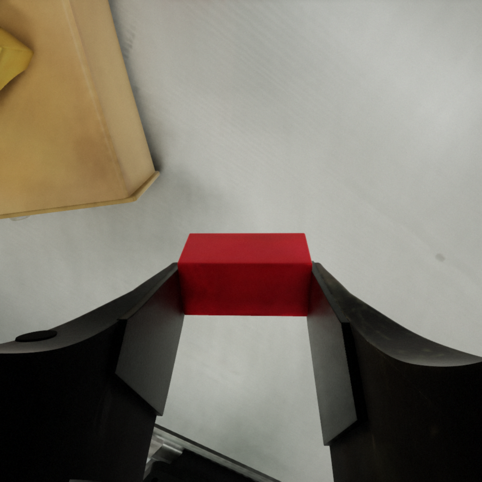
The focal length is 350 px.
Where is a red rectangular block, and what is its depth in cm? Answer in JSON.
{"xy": [226, 272], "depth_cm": 13.2}
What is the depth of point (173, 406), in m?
0.358
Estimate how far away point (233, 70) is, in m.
0.228
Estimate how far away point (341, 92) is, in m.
0.232
